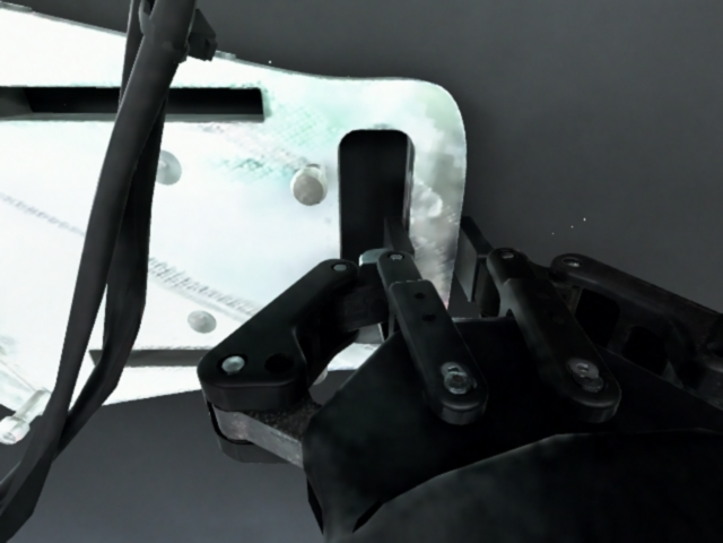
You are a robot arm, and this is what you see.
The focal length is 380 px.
Of the surface at (208, 503) and the surface at (288, 91), nearest the camera position is the surface at (288, 91).
The camera sees the surface at (254, 465) at a depth of 258 mm.
By my estimate, the surface at (632, 41) is 140 mm from the camera.
The surface at (267, 408) lies at roughly 80 mm from the camera.
Relative to the camera, the surface at (176, 307) sits at a depth of 167 mm.
The range from the camera to the surface at (552, 148) is 159 mm.
